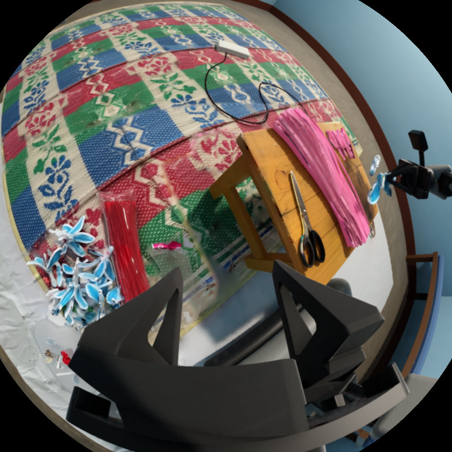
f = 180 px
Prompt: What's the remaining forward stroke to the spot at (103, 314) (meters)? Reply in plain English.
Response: Only counting the approach direction, the spot at (103, 314) is forward of the fingertip plane by 0.100 meters.

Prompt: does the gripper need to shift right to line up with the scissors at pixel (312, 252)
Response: yep

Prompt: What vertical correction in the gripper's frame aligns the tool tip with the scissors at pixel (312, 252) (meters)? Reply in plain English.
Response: In the tool frame, the vertical correction needed to align with the scissors at pixel (312, 252) is 0.082 meters down.

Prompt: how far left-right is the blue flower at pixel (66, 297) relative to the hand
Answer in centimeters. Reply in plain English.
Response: Lining my fingers up with the blue flower at pixel (66, 297) takes a sideways move of 35.3 centimeters left.

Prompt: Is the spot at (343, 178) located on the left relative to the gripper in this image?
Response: nope

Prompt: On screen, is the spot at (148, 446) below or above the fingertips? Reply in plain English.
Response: In the shot, the spot at (148, 446) is below the fingertips.

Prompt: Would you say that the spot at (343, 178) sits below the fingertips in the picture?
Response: Nope.

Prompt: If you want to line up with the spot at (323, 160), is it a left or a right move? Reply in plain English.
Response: In the photo, the spot at (323, 160) is found to the right of the gripper.

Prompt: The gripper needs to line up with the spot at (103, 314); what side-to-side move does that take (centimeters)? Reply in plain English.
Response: Measured left/right from the fingertips, the spot at (103, 314) sits 27.4 centimeters left.

